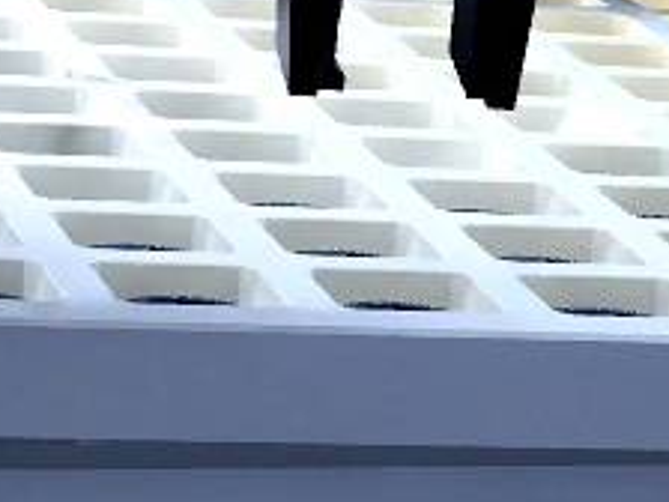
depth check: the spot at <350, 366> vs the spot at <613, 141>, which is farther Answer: the spot at <613, 141>
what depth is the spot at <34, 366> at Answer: approx. 0.683 metres
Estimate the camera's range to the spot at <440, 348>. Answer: approx. 0.699 metres
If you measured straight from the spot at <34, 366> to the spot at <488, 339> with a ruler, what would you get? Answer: approx. 0.072 metres
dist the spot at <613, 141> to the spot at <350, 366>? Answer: approx. 0.173 metres
